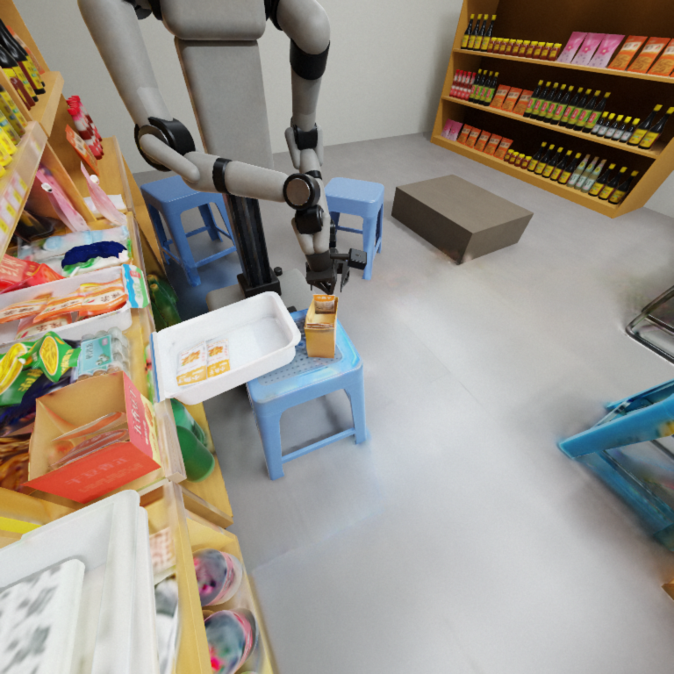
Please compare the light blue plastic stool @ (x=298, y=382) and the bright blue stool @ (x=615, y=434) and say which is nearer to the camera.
The light blue plastic stool.
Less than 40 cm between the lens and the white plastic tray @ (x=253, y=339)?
No.
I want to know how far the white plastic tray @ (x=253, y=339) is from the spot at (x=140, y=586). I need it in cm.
52.6 cm.
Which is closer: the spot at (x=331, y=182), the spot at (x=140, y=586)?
The spot at (x=140, y=586).
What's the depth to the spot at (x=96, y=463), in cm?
44.4 cm.
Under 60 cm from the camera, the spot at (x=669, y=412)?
No.
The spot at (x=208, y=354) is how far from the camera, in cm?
74.6 cm.
